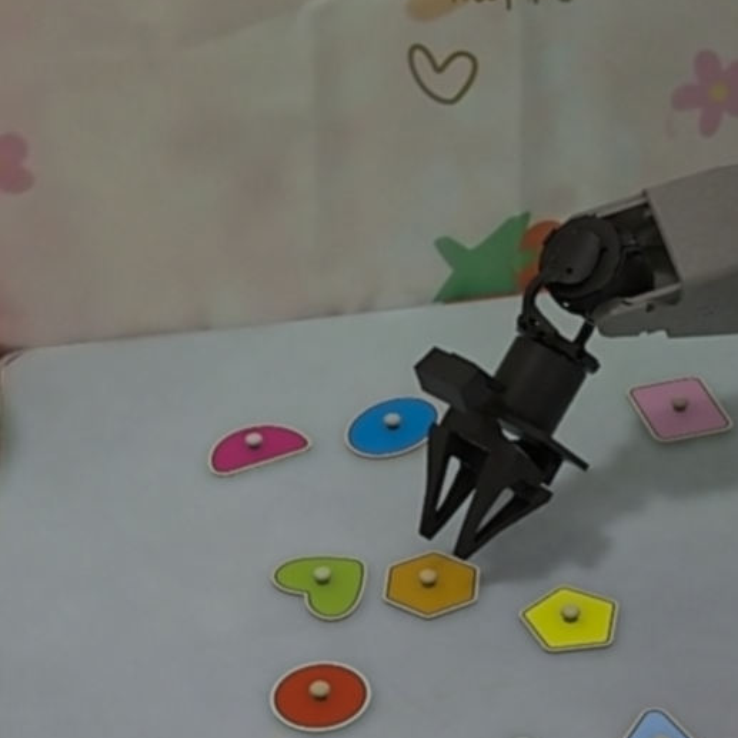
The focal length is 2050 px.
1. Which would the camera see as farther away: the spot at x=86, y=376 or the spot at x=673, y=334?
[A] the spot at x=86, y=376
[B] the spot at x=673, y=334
A
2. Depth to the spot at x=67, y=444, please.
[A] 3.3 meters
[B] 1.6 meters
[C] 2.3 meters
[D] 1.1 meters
B
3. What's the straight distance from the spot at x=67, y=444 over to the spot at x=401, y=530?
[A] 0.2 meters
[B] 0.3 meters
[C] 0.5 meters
B
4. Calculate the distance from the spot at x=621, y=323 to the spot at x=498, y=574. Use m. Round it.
0.2 meters
